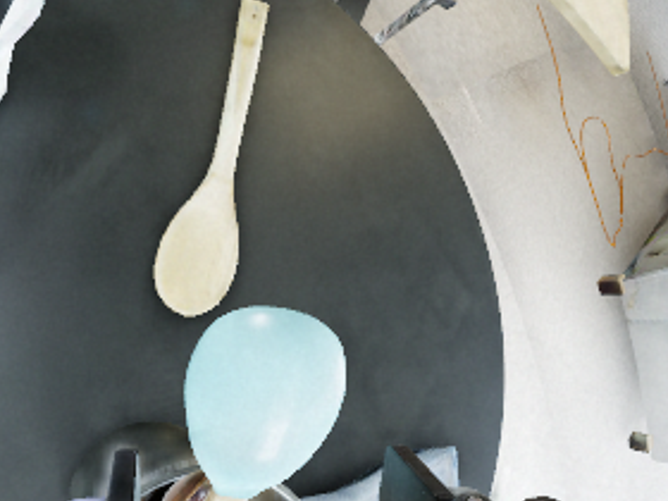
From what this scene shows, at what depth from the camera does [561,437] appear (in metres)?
1.816

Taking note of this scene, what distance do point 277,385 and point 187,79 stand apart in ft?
1.097

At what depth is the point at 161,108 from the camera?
16.10 inches

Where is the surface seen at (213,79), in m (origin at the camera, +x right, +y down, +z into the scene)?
(-0.095, -0.149, 0.436)

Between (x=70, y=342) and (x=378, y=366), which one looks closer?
(x=70, y=342)

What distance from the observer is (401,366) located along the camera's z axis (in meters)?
0.499

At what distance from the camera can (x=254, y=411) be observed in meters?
0.168

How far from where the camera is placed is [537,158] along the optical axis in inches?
73.45

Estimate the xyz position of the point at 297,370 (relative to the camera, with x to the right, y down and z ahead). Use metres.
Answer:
(-0.012, 0.039, 0.168)

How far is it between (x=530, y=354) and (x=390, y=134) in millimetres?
1428

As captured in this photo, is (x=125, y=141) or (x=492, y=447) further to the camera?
(x=492, y=447)

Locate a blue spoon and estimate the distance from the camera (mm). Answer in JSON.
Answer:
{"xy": [254, 380], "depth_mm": 166}

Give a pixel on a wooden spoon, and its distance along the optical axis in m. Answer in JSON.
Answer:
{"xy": [203, 268], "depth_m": 0.403}

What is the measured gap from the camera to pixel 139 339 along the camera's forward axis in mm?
376

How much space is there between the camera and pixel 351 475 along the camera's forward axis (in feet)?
1.509

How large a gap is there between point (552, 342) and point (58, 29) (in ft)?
5.951

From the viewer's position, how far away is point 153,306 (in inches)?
15.17

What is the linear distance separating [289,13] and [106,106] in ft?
0.678

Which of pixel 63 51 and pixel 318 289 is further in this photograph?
pixel 318 289
